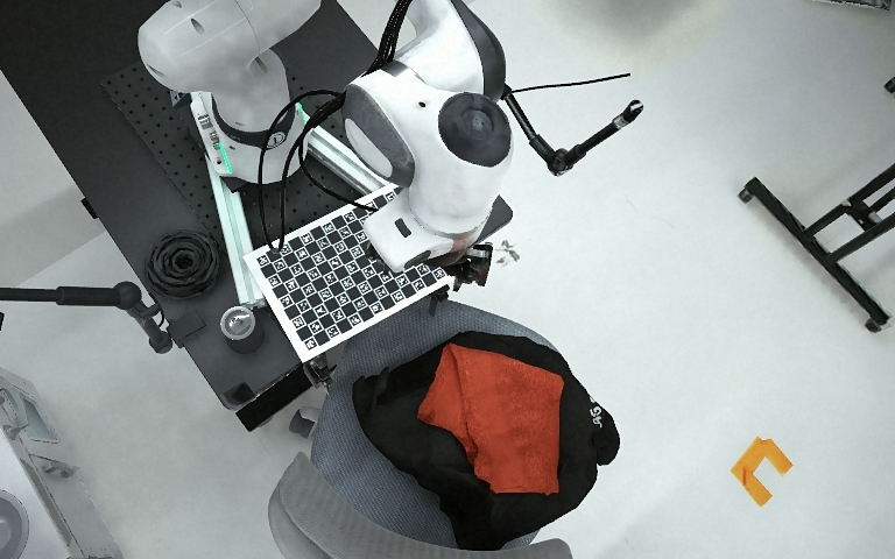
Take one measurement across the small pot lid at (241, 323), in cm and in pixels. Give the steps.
Actual span ~ 5.3 cm
Edges: (220, 323), (255, 323)
Apparent span = 255 - 220 = 35 px
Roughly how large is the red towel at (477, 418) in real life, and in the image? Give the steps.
Actual span ~ 25.6 cm
Edges: (419, 406), (559, 437)
Apparent span = sqrt((559 - 419)**2 + (437 - 406)**2) = 143 px
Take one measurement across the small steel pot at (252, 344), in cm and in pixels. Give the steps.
Actual span ~ 5.9 cm
Edges: (230, 348), (264, 330)
Apparent span = sqrt((264 - 230)**2 + (348 - 330)**2) = 38 px
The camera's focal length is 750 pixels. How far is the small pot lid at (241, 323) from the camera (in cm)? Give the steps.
Distance = focal length * actual span / apparent span = 750 * 5.3 / 35 = 113.6 cm
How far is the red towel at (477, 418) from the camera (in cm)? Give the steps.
Distance = focal length * actual span / apparent span = 750 * 25.6 / 143 = 134.3 cm
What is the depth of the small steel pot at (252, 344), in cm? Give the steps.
Distance = focal length * actual span / apparent span = 750 * 5.9 / 38 = 116.4 cm
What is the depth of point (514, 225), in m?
2.23
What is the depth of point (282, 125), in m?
1.16
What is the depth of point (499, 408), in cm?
127.8
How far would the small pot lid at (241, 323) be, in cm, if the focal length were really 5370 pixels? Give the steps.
Distance = focal length * actual span / apparent span = 5370 * 5.3 / 35 = 813.2 cm
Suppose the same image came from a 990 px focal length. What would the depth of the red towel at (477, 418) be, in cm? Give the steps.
Distance = focal length * actual span / apparent span = 990 * 25.6 / 143 = 177.2 cm
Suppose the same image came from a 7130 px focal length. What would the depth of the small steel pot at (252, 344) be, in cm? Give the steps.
Distance = focal length * actual span / apparent span = 7130 * 5.9 / 38 = 1107.0 cm
